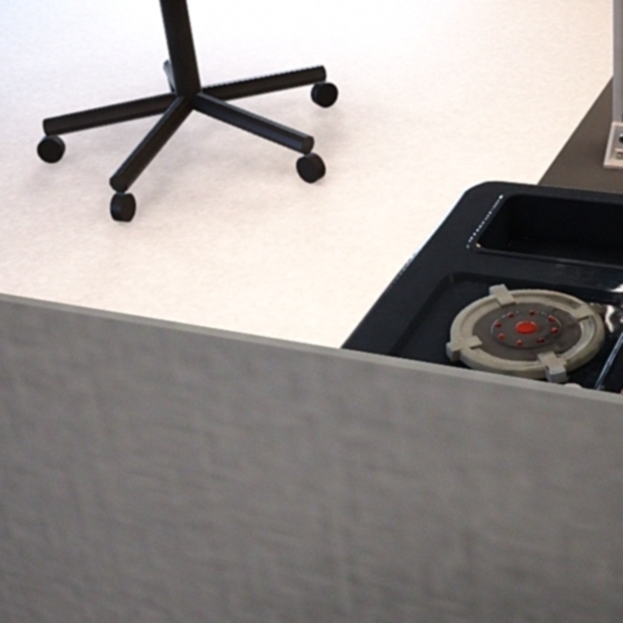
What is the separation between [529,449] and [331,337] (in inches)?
68.02

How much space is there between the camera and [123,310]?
225.0cm

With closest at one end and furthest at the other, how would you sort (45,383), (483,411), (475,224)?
(483,411), (45,383), (475,224)

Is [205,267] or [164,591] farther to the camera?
[205,267]

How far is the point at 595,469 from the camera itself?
36.8 cm

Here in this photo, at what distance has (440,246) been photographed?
816 mm

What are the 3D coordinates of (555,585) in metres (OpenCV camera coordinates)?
(0.072, 0.081, 0.397)

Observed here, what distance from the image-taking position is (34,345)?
1.457ft

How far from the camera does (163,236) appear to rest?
2464 millimetres

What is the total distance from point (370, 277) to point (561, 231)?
138.7 cm

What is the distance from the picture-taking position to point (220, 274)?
7.592ft

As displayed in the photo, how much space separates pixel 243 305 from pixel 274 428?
5.926 feet

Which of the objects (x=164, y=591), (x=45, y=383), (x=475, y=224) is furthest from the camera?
(x=475, y=224)

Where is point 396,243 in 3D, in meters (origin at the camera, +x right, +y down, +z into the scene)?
(0.148, -0.117, 2.335)

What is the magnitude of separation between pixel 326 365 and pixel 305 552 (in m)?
0.079

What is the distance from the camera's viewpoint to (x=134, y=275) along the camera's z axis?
2347mm

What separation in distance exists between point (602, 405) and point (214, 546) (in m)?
0.160

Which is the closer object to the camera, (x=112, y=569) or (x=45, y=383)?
(x=45, y=383)

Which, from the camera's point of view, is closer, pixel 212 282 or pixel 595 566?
pixel 595 566

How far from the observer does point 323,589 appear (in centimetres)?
44.4

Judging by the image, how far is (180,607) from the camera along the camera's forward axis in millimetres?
484

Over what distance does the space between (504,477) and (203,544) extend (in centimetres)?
12.3

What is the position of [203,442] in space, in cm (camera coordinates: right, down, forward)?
(-3.5, 4.2, 43.2)
